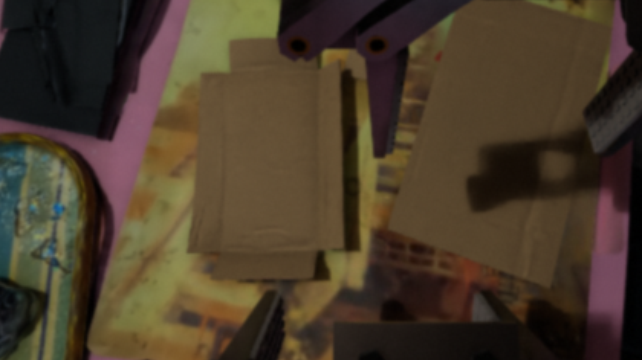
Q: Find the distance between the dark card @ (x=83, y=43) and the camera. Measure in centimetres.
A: 31.1 centimetres
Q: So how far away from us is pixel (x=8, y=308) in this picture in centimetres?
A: 26.0 centimetres
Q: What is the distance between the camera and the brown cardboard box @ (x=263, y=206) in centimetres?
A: 27.6 centimetres
